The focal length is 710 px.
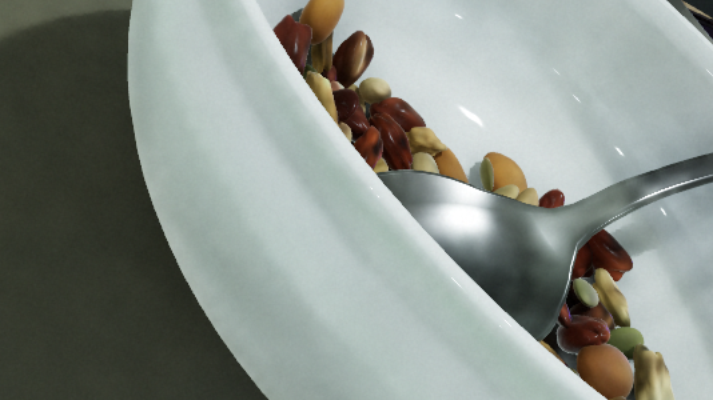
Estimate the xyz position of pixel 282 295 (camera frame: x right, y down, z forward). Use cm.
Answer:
(-0.8, 1.0, 7.5)

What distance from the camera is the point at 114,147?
148mm

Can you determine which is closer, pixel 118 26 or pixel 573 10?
pixel 118 26

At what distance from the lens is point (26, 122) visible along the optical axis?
0.139 metres

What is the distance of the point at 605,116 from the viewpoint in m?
0.204

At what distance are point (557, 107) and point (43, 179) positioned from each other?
0.140m

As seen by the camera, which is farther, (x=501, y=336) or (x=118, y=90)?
(x=118, y=90)

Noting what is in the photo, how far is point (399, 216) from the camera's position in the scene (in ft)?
0.209

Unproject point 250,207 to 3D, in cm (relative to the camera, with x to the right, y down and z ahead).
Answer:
(-1.1, 0.1, 7.5)

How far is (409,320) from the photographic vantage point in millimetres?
68

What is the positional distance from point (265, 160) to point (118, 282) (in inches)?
2.64

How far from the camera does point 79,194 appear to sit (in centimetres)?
13.5

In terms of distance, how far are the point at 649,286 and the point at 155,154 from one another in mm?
142

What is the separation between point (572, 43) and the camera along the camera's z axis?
0.662 feet

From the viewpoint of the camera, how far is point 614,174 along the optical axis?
0.660 feet

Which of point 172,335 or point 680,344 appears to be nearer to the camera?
point 172,335

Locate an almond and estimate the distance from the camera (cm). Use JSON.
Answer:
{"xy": [512, 172], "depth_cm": 18.8}
